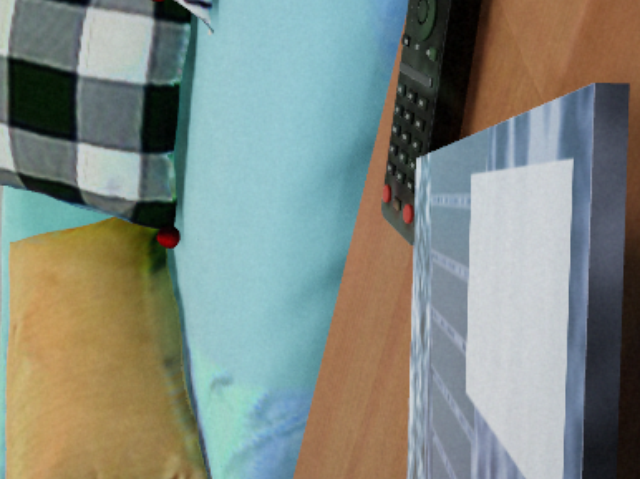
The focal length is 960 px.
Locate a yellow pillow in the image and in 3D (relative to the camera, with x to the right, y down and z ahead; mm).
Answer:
[128, 445], at (-225, 241, 1123)

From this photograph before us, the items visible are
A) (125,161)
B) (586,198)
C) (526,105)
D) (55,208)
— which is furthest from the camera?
(55,208)

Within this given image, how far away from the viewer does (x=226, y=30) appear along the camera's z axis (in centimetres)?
99.4

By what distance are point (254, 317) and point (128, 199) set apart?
40.3 cm

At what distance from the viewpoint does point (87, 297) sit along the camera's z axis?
128.1 centimetres

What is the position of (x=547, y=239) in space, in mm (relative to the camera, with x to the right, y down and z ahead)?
(30, 0, 128)

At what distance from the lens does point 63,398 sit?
1.168m

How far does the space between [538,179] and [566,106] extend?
0.056 feet

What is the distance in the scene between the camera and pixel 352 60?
71.4 centimetres

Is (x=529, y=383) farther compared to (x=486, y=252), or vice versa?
(x=486, y=252)

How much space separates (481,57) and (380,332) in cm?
16.5

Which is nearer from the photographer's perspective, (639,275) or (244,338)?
(639,275)

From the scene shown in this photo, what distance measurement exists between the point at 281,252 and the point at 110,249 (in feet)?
1.902

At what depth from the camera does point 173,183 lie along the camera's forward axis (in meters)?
1.258

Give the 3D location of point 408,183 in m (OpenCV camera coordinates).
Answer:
(0.037, -0.024, 0.402)

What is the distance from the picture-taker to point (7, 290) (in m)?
1.483

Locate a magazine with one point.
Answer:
[503,401]

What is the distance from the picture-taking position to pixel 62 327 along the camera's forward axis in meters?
1.246

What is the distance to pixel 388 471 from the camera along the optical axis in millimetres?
480
